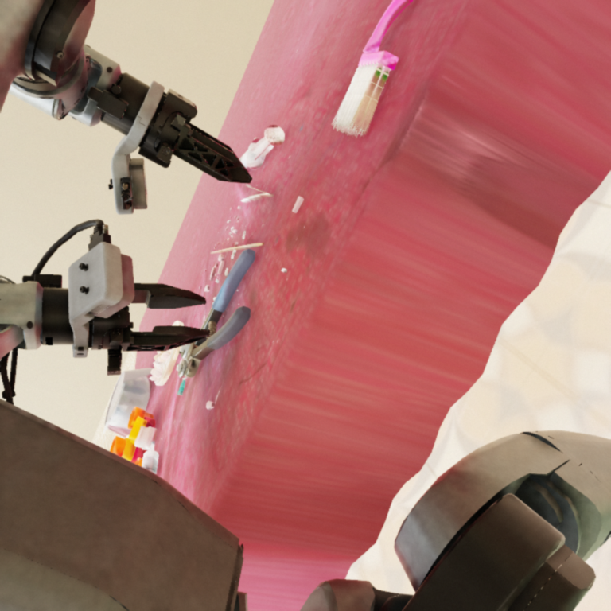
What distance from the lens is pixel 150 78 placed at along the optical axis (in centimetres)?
157.9

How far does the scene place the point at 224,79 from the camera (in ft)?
5.358

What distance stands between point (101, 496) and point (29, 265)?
152.0 cm

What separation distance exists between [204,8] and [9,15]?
1.464 m

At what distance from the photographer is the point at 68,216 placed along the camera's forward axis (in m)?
1.630

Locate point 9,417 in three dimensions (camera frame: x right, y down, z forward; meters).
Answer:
(-0.169, 0.064, 0.322)

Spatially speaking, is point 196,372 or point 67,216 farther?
point 67,216

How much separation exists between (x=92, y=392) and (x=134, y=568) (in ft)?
5.408

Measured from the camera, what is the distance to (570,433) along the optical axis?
516mm

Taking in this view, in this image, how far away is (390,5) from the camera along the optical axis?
42.3 cm

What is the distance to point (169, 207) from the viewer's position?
170.0cm

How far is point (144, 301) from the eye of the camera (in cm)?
53.1

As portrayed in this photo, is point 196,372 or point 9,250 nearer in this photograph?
point 196,372

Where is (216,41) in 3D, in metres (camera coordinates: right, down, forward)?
(-0.251, -0.745, 1.597)

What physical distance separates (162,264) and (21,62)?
147.6cm

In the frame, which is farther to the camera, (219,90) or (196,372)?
(219,90)

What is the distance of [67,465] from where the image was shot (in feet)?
1.021
